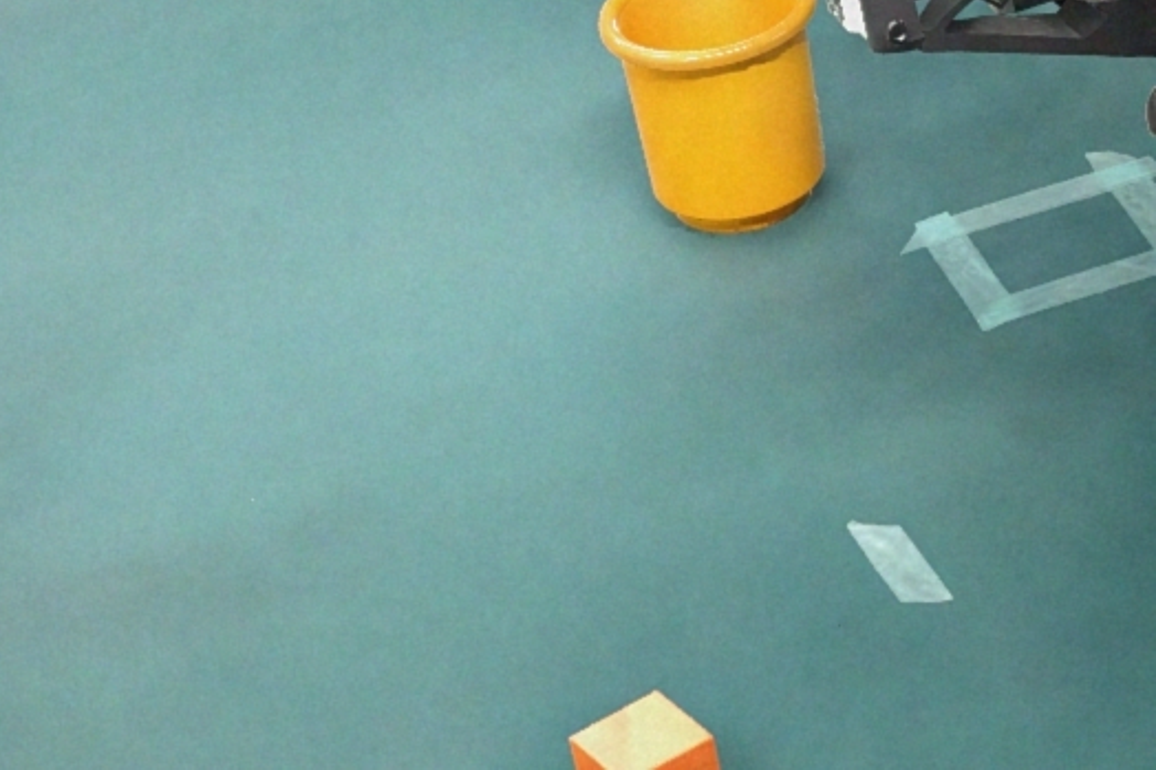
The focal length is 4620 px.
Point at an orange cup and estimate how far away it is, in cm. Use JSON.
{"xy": [711, 9], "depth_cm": 130.0}
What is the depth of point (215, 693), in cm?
115.5
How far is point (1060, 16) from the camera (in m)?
1.024
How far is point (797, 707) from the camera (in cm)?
110.4
